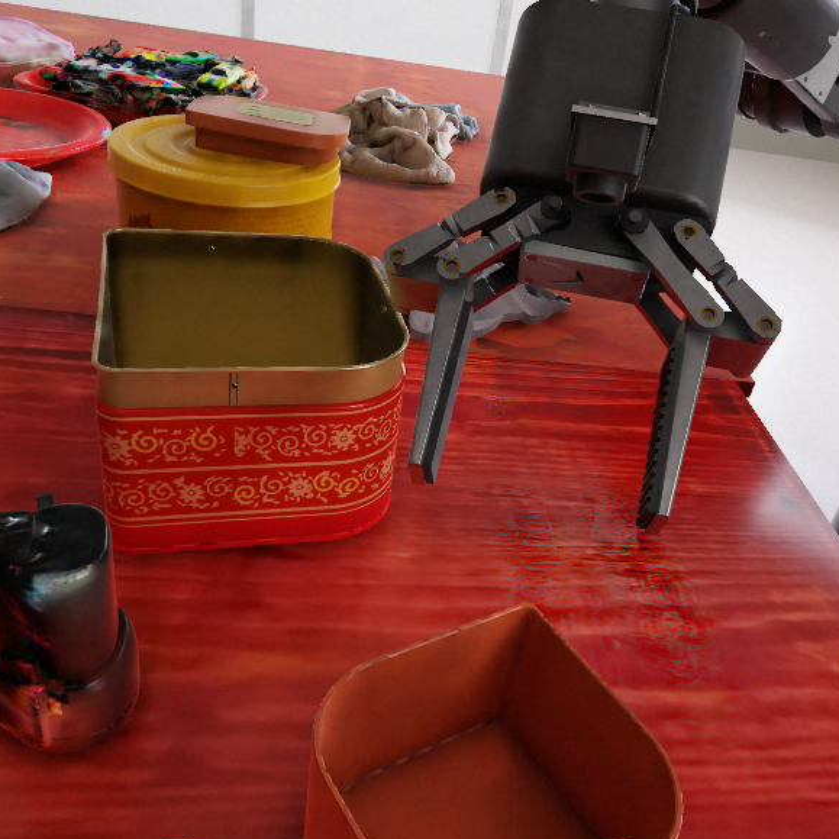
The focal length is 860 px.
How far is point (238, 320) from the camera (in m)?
0.476
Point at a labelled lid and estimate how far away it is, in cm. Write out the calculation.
Pixel: (293, 141)
Edge pixels: (185, 117), (344, 143)
Size in the image = √((344 − 185)² + (143 − 117)²) = 161 px
True size ≈ 9.4 cm
Depth = focal length × true size / size in the image = 860 × 9.4 / 161 = 50.2 cm
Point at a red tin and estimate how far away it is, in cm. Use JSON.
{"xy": [189, 323], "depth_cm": 46.9}
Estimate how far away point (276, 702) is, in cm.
32.4
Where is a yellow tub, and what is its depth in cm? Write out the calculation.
Pixel: (193, 171)
Edge pixels: (107, 138), (325, 196)
Size in the image = √((325 − 107)² + (196 − 138)²) = 226 px
True size ≈ 13.3 cm
Depth = focal length × true size / size in the image = 860 × 13.3 / 226 = 50.6 cm
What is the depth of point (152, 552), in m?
0.376
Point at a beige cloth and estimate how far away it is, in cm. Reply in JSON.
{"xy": [365, 151], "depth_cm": 83.9}
